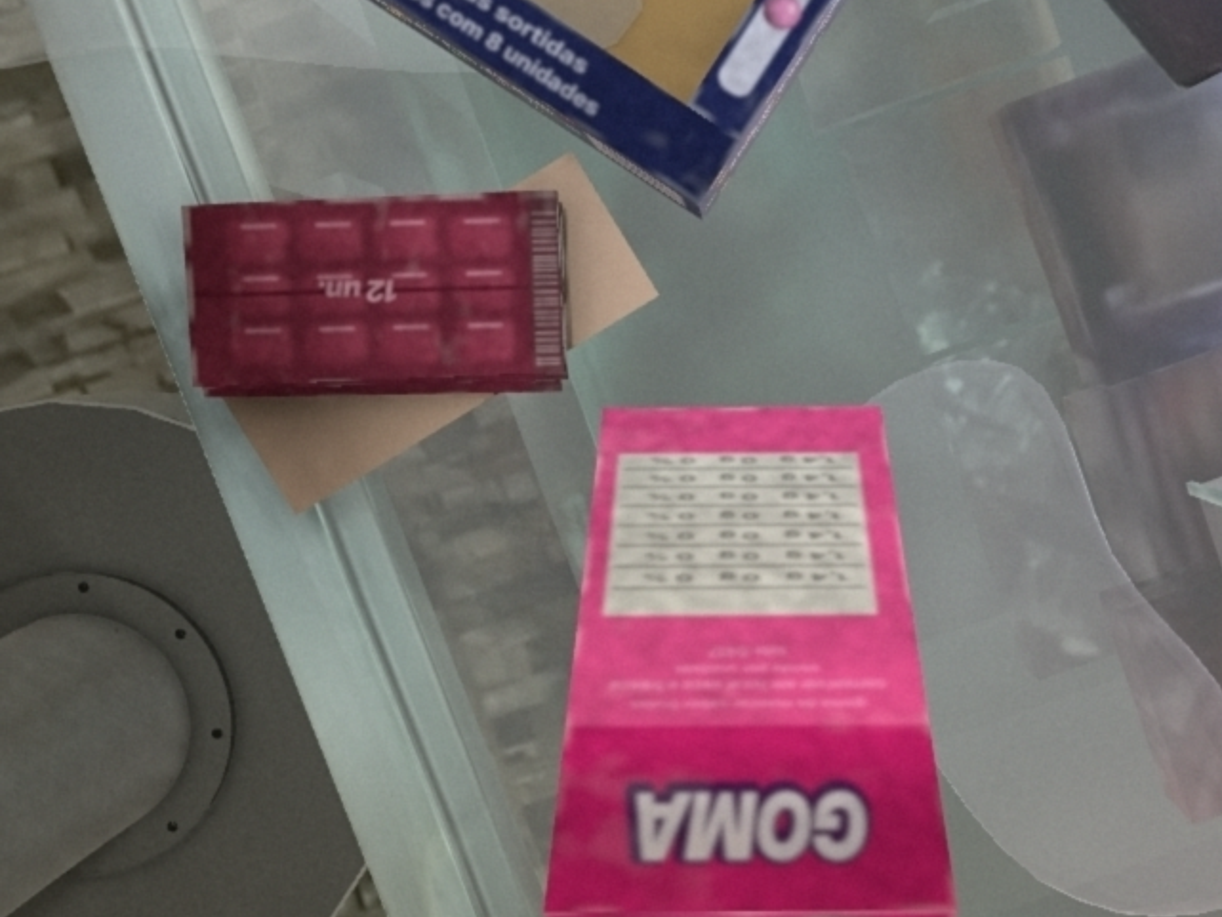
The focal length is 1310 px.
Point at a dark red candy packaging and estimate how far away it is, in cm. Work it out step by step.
Pixel: (386, 294)
Edges: (187, 303), (564, 290)
Size in the image = sqrt((564 - 187)^2 + (303 - 290)^2) = 377 px
Real size ≈ 10.2 cm
Distance = focal length * real size / size in the image = 1310 * 10.2 / 377 = 35.4 cm
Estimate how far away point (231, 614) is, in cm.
107.5
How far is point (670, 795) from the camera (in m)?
0.184
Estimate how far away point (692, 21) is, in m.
0.372
